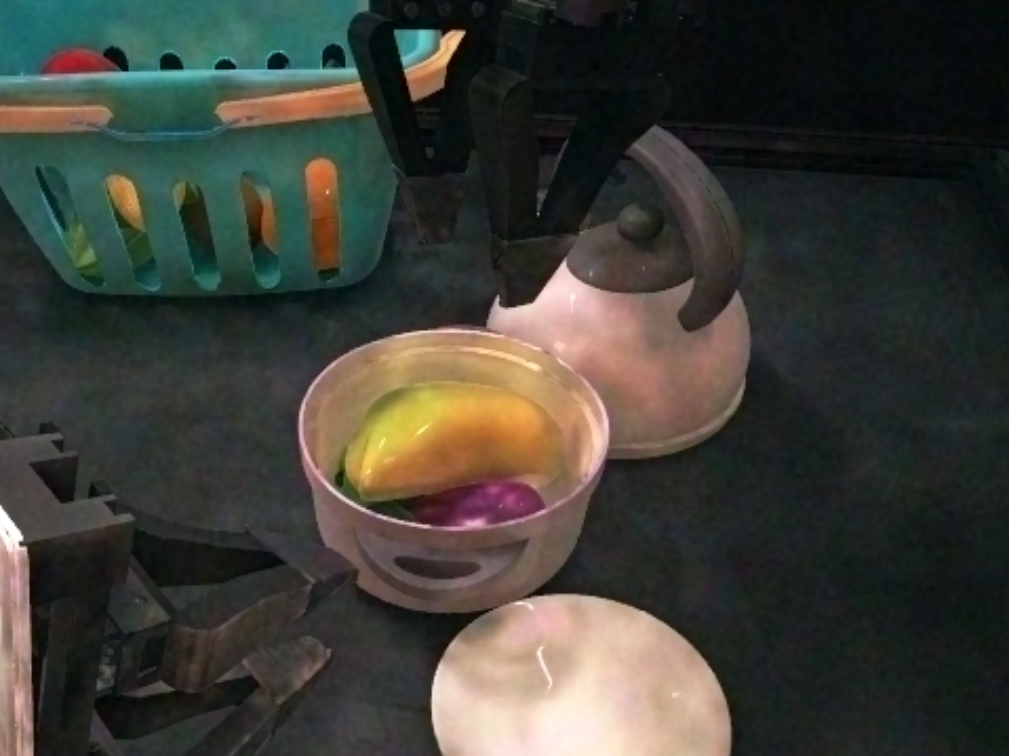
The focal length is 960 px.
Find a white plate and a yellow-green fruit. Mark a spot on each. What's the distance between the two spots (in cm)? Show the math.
White plate: at (567, 712), depth: about 33.8 cm
Yellow-green fruit: at (394, 439), depth: about 35.1 cm
Offset across the image: about 11.4 cm
Depth offset = 35.1 - 33.8 = 1.3 cm
Distance = sqrt(offset across the image^2 + depth offset^2) = sqrt(11.4^2 + 1.3^2) = 11.5 cm
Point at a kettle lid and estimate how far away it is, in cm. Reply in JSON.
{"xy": [618, 264], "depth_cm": 40.6}
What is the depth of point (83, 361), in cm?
49.1
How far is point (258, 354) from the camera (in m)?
0.492
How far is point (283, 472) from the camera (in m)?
0.430
